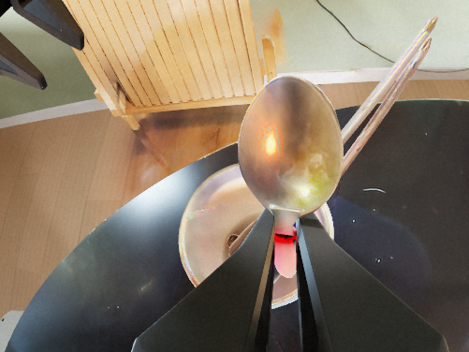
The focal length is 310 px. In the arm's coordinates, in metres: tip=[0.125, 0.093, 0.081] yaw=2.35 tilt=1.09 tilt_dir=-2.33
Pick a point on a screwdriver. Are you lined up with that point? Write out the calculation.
Screwdriver: pixel (394, 72)
Where the gripper would land if lowered vertically: (291, 245)
Gap right in the image ≈ 0.045 m
Gap up in the image ≈ 0.046 m
Image right, in the arm's axes = (cos(yaw), sin(yaw)) = (cos(2.35), sin(2.35)) = (-0.703, 0.711)
Image up, in the arm's axes = (-sin(yaw), cos(yaw)) = (-0.711, -0.703)
Move = gap right × image right + gap up × image up = 0.045 × (-0.703, 0.711) + 0.046 × (-0.711, -0.703) = (-0.064, 0.000) m
Goal = tip + move = (0.125, 0.093) + (-0.064, 0.000) = (0.061, 0.093) m
Length of the move = √((-0.064)² + 0.000²) = 0.064 m
Lined up (within 0.02 m)? 0.064 ≥ 0.02, so no
